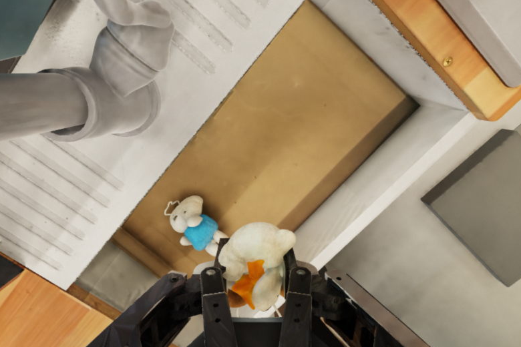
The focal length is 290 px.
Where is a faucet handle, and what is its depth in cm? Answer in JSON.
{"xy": [145, 31], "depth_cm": 13.5}
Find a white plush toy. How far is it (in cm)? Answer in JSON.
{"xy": [249, 257], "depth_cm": 17.3}
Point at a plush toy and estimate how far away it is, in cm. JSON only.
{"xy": [196, 226], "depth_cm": 30.0}
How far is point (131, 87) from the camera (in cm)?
14.9
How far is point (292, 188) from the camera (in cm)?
31.2
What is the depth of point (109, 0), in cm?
8.8
